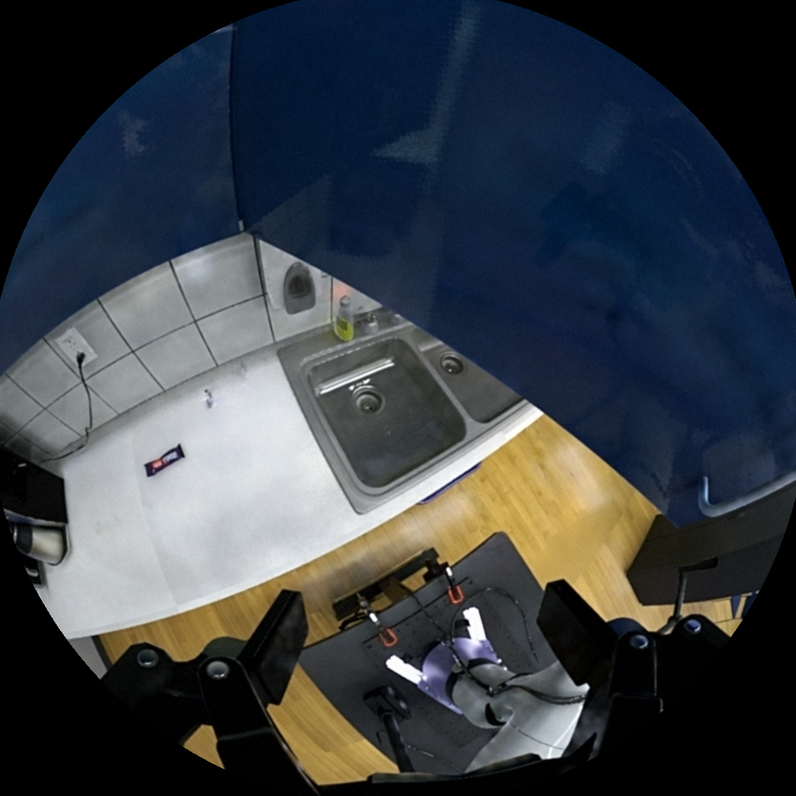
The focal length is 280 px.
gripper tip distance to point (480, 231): 15.1 centimetres
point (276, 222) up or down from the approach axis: up
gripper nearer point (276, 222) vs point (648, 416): point (648, 416)
